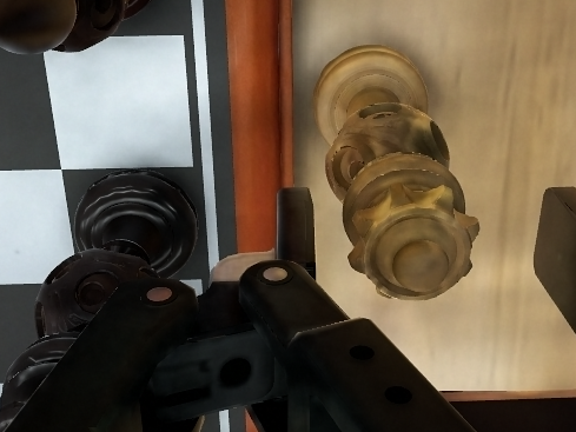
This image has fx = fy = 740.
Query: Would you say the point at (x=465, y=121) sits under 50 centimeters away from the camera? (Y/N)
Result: Y
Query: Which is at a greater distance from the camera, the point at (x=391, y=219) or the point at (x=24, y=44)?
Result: the point at (x=391, y=219)
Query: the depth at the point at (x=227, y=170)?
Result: about 22.5 centimeters
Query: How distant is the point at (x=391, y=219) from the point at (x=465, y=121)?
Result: about 10.8 centimeters
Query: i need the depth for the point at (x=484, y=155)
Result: about 24.7 centimeters
